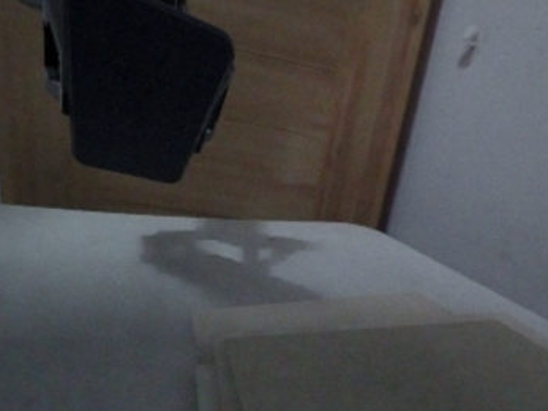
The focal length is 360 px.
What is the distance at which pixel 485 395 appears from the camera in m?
0.136

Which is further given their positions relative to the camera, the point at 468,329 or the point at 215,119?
the point at 215,119

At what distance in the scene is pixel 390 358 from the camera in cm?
16.0

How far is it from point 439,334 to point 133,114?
0.705 feet

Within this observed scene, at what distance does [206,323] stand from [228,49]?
0.462 feet

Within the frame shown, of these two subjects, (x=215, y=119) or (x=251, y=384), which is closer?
(x=251, y=384)

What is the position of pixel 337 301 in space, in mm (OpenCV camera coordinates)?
(49, 73, 247)

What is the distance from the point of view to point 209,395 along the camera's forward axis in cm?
13.7

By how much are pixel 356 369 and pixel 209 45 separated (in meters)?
0.162

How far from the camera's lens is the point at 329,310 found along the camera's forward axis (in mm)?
231

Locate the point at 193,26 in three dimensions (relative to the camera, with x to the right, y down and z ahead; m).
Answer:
(-0.032, -0.074, 0.176)

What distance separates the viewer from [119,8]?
0.169 m

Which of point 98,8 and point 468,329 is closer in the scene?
point 98,8

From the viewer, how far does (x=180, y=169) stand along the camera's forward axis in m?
0.271

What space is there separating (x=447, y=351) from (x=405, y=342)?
2.2 cm

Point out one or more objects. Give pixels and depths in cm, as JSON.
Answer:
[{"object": "phone", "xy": [174, 68], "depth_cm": 19.4}]

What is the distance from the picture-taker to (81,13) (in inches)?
6.78

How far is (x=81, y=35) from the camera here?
181 mm
